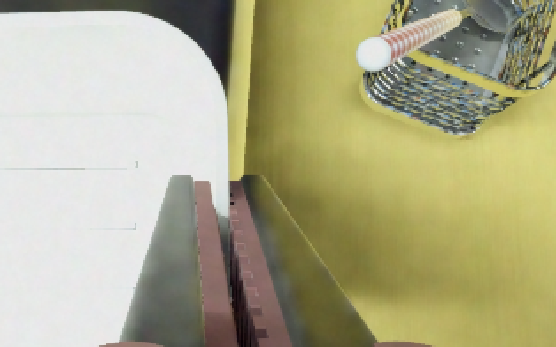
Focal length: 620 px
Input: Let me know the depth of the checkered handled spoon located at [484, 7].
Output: 40.4 cm
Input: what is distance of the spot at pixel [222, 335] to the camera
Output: 5.9 cm
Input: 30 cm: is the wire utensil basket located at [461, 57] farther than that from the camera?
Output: Yes
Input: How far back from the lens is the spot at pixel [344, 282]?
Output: 38.2 cm
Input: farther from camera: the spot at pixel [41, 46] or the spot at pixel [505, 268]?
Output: The spot at pixel [505, 268]
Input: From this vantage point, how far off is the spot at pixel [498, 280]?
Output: 39.2 cm
